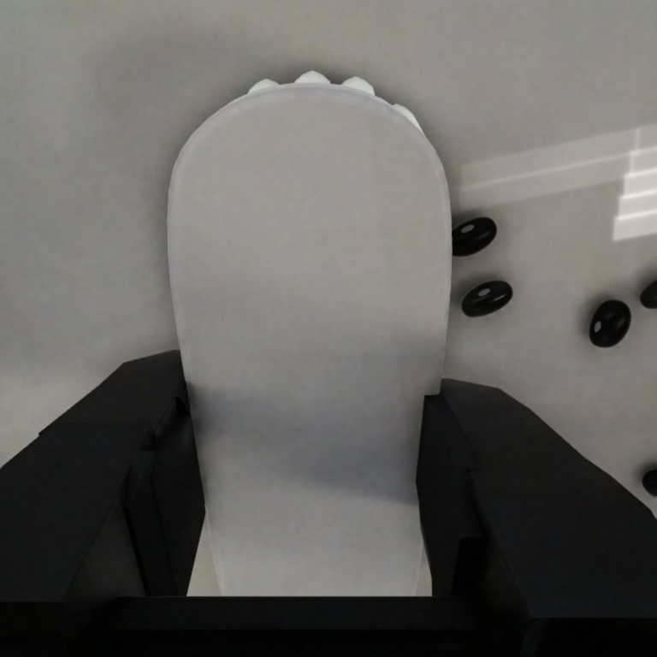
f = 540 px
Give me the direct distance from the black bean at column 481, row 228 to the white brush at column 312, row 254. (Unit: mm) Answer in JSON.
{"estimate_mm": 35}
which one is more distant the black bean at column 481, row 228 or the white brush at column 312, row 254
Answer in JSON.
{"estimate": "black bean"}
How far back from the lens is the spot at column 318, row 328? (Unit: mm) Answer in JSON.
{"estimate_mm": 70}
